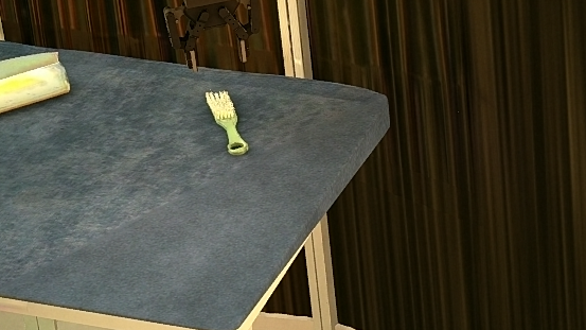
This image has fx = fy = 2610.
Q1. What's the depth to the green brush at (223, 106)?
A1. 3.89 m.

Q2. What's the depth to the spot at pixel (258, 243)?
A2. 3.61 m.

Q3. What's the depth to the spot at pixel (191, 10)?
A3. 3.76 m.

